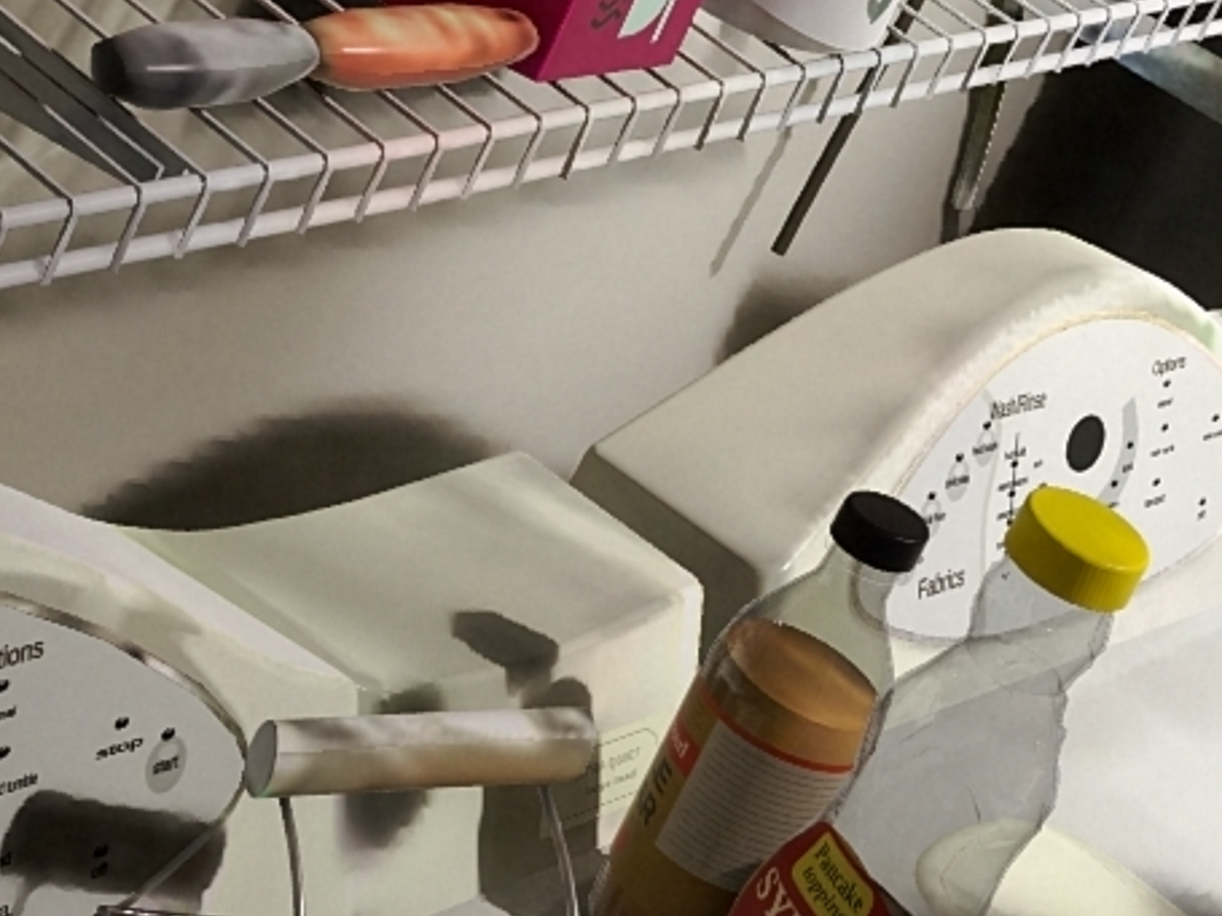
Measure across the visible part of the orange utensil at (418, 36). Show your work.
True size: about 2.3 cm
Endpoints: (417, 5), (422, 85)
Size in the image = sqrt((422 - 417)^2 + (85 - 5)^2) = 80 px
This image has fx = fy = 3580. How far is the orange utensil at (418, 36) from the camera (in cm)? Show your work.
Distance = focal length * true size / size in the image = 3580 * 2.3 / 80 = 102.9 cm
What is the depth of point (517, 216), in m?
1.832
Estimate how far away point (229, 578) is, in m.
1.207
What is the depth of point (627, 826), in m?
1.245
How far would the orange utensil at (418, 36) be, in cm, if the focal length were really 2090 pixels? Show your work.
Distance = focal length * true size / size in the image = 2090 * 2.3 / 80 = 60.1 cm
